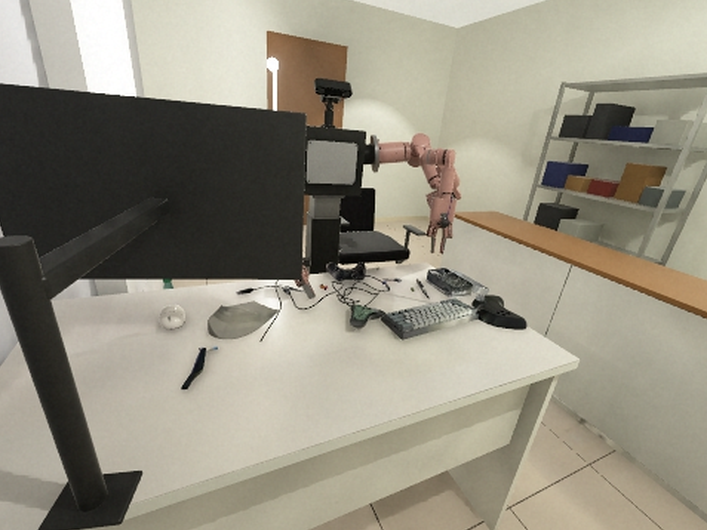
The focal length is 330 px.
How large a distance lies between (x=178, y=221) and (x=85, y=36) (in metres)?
1.00

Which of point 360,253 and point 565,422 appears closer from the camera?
point 565,422

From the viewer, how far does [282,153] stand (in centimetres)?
69.9

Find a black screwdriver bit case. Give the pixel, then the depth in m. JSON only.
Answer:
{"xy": [451, 283], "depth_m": 1.186}

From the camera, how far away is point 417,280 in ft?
4.13

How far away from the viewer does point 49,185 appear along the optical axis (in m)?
0.65

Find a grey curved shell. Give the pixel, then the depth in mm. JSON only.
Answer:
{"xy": [243, 319], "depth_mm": 939}

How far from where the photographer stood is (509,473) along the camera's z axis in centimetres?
109.6

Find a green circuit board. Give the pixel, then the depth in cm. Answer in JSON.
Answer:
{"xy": [366, 313], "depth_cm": 97.8}

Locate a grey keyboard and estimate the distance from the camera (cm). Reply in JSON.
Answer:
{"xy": [409, 320], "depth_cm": 94.4}

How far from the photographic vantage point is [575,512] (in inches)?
50.47

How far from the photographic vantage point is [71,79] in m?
1.11

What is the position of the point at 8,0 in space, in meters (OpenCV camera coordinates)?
(-0.922, -0.708, 0.885)

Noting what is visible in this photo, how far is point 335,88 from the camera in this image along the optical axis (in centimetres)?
131.6

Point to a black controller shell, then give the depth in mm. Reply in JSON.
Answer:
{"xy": [489, 313], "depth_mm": 1036}

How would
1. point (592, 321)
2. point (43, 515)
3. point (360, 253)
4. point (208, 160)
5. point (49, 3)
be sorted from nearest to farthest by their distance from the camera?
point (43, 515) → point (208, 160) → point (49, 3) → point (592, 321) → point (360, 253)

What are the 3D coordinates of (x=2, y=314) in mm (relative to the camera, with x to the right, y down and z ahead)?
(-781, 110, 745)

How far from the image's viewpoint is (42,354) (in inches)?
14.35

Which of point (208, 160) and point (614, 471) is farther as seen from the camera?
point (614, 471)

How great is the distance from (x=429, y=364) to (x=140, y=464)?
60.9 centimetres

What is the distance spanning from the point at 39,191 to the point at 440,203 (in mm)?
1061

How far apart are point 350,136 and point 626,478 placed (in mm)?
1885
